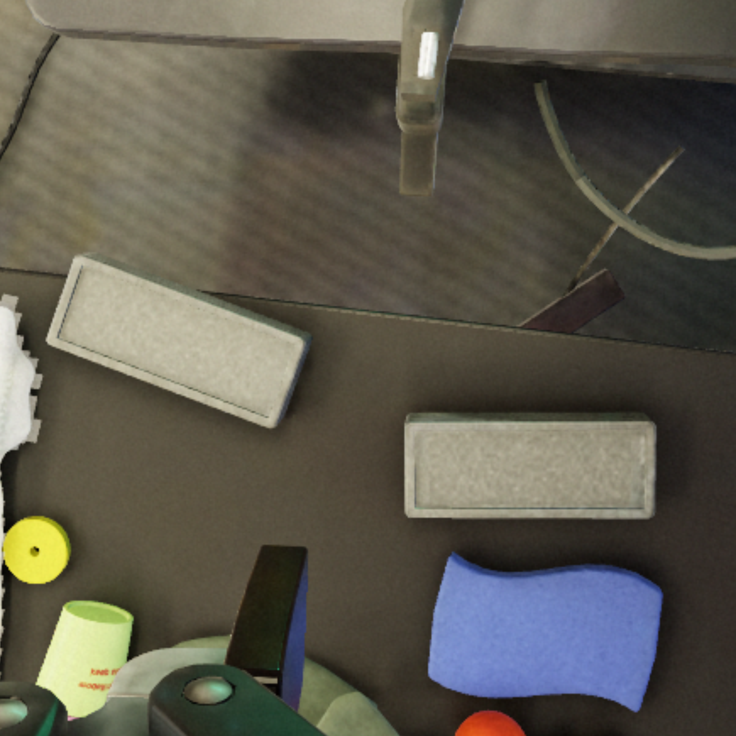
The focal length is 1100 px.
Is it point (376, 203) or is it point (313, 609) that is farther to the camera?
point (376, 203)

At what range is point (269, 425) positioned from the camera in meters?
0.558

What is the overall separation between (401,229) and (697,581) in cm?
77.7

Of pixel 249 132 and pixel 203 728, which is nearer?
pixel 203 728

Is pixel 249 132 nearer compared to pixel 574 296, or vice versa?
pixel 574 296

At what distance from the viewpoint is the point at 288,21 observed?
0.462 m

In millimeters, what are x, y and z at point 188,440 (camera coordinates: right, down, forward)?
(-97, 39, 593)

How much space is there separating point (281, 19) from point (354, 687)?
0.353 metres

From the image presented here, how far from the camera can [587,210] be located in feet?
4.188

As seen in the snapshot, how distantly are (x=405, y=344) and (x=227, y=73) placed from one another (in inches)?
31.72

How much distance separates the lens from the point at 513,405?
22.74 inches

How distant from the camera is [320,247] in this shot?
4.280ft

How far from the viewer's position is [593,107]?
1.262 meters

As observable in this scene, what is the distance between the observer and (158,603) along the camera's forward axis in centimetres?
60.5

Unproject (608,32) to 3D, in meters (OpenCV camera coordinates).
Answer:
(0.101, -0.140, 0.455)

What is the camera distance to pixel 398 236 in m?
1.296

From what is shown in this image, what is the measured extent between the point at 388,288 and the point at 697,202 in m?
0.375

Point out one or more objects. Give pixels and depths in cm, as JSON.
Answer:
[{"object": "grey block", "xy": [469, 461], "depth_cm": 55.5}, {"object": "yellow disc", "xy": [54, 535], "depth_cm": 59.4}, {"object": "blue block", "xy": [616, 645], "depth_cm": 57.1}]
